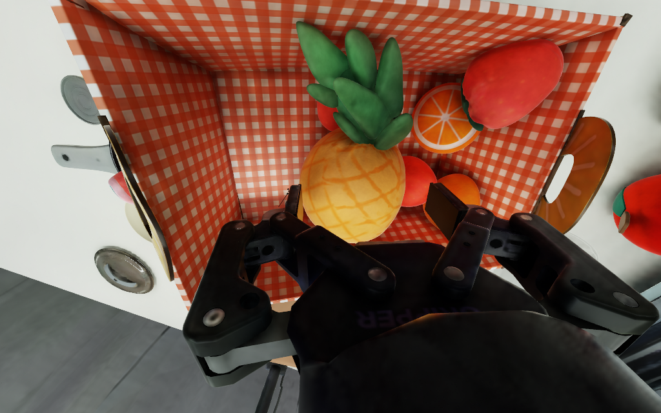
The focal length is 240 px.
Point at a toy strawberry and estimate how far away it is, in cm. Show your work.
Position in the image: (517, 87)
Endpoints: (501, 46), (524, 116)
Apparent span = √((524 − 501)² + (116 − 46)²) = 74 px
Real span ≈ 4.5 cm
Depth = focal length × real span / apparent span = 240 × 4.5 / 74 = 14.6 cm
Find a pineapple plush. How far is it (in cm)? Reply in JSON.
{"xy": [370, 178], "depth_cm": 15.4}
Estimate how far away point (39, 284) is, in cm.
100.3
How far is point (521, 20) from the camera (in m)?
0.12
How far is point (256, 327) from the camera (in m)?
0.07
